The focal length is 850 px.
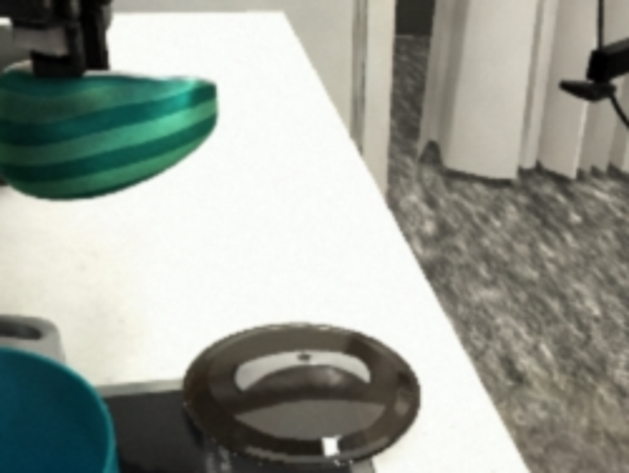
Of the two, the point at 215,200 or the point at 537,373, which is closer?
the point at 215,200

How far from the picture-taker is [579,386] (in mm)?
1808

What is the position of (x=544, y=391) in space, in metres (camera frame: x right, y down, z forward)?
(0.496, 0.333, 1.792)

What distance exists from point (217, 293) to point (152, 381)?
0.293 ft

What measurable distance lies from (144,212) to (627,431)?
1.403 m

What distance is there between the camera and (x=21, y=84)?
1.171 ft

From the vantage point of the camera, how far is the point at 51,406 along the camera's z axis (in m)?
0.293

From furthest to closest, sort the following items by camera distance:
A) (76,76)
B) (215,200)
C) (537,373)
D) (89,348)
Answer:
(537,373) → (215,200) → (89,348) → (76,76)

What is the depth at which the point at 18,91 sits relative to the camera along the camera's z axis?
35.7cm

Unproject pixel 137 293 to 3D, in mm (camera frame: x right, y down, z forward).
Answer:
(-100, 32, 482)

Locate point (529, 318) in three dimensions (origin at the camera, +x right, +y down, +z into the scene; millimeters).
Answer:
(524, 200, 2039)

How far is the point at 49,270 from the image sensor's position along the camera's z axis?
502 millimetres

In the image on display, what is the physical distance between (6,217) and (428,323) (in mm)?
285

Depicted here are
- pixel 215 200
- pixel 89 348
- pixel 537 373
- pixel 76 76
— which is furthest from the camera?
pixel 537 373

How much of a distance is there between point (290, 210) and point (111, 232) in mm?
117

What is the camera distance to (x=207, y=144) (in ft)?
2.204

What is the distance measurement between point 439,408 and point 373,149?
0.837 meters

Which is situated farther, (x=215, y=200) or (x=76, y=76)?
(x=215, y=200)

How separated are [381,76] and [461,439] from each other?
83.8 cm

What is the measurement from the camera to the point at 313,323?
45.8 centimetres

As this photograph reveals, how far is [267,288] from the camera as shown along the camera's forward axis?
48.9 centimetres

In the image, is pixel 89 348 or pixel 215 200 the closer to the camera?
pixel 89 348

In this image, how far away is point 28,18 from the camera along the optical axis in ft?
1.030
